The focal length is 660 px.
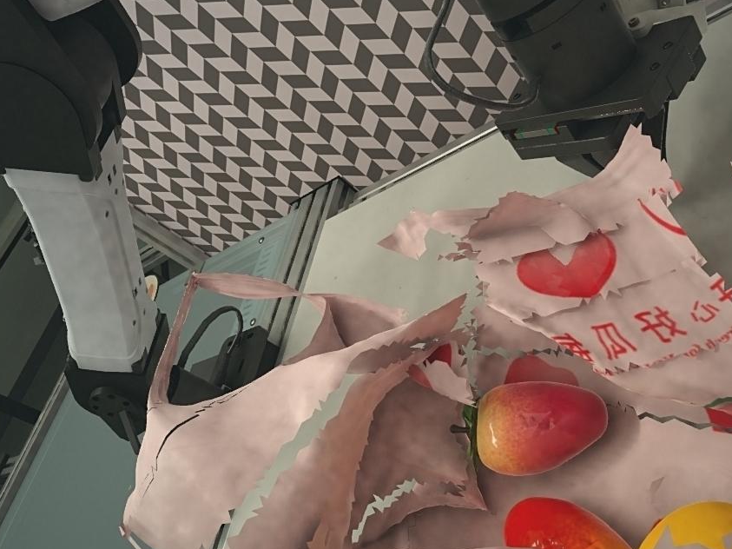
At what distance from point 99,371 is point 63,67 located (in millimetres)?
261

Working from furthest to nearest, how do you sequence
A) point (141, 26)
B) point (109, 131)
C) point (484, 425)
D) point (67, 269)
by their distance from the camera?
point (141, 26) → point (67, 269) → point (109, 131) → point (484, 425)

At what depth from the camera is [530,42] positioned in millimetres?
324

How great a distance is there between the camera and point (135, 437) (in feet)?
1.797

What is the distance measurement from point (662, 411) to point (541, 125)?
0.545 feet

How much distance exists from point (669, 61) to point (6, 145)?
352 millimetres

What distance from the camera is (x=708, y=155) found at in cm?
40.5

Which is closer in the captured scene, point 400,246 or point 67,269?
point 400,246

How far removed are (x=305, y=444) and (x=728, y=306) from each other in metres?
0.361

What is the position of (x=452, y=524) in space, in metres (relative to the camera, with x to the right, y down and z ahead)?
(0.052, 0.150, 0.394)

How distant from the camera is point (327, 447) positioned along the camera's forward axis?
335 millimetres

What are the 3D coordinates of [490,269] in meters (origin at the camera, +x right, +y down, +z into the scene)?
(0.064, -0.002, 0.336)

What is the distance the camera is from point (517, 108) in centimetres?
32.6

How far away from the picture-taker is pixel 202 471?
0.343 metres

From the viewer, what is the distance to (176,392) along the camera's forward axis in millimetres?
582

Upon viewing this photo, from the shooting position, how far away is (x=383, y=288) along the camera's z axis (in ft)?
1.943

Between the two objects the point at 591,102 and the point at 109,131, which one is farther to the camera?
the point at 109,131
